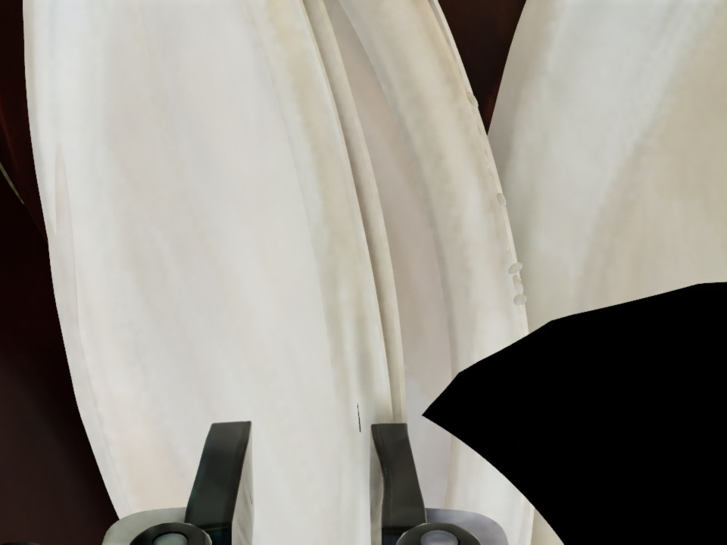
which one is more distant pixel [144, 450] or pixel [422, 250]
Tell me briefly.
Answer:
Between pixel [144, 450] and pixel [422, 250], the greater distance from the camera belongs to pixel [144, 450].
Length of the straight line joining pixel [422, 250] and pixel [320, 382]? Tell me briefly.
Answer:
The actual distance between pixel [422, 250] and pixel [320, 382] is close to 40 mm.
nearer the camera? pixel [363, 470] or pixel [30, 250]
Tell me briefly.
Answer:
Between pixel [363, 470] and pixel [30, 250], the lens is nearest to pixel [363, 470].
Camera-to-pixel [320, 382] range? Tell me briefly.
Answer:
In camera coordinates, pixel [320, 382] has a depth of 247 mm.
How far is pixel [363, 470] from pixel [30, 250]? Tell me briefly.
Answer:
Measured in 3D, the distance from pixel [363, 470] to pixel [30, 250] is 335 mm.
